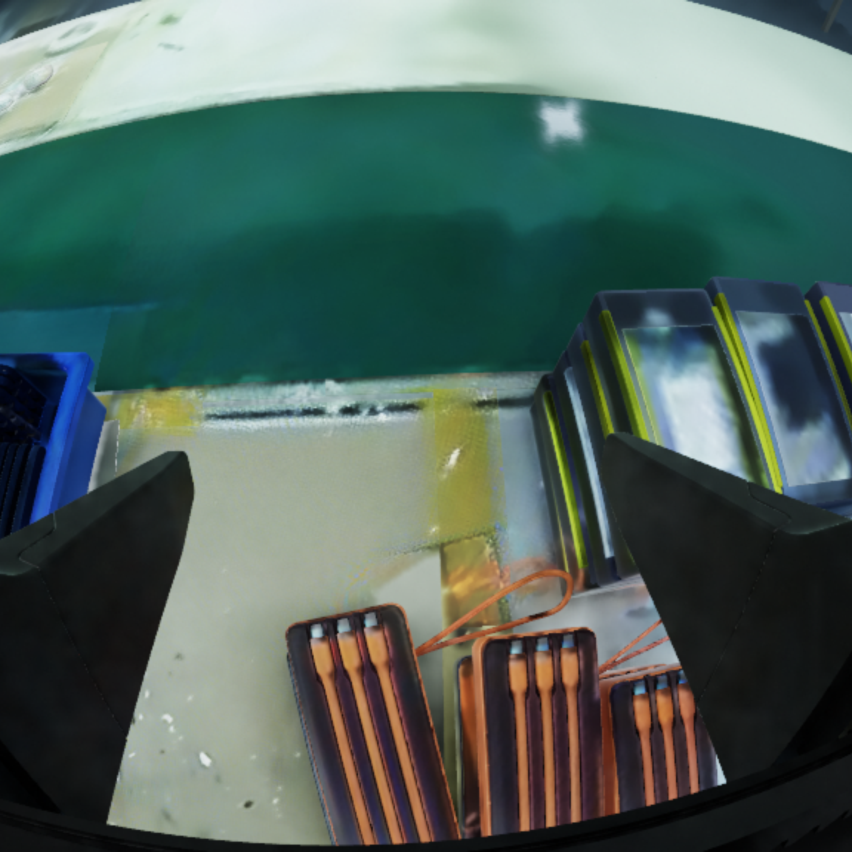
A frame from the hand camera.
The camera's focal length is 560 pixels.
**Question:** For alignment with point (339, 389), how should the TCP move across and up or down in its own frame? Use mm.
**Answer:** 28 left, 100 down

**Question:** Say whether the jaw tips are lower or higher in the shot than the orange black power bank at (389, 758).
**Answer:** higher

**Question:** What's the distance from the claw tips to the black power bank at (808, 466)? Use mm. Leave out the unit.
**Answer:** 242

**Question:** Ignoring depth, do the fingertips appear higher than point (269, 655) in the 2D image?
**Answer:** yes

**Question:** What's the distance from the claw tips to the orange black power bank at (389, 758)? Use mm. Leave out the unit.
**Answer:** 220

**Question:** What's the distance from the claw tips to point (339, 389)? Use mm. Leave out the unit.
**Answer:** 312

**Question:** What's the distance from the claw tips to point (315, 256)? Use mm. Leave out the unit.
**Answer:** 400

